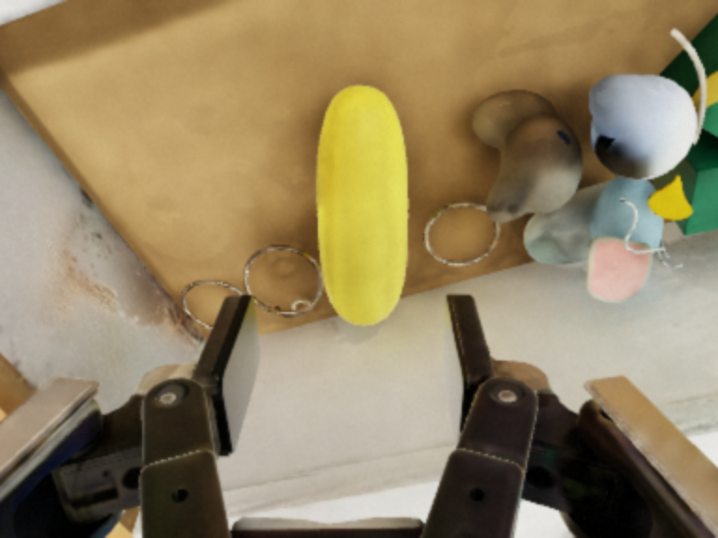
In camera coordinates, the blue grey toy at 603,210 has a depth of 20 cm.
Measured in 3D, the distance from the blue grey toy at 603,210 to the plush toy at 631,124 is 4 cm.
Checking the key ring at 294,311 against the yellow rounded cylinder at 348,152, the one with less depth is the yellow rounded cylinder.
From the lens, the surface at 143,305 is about 24 cm away.
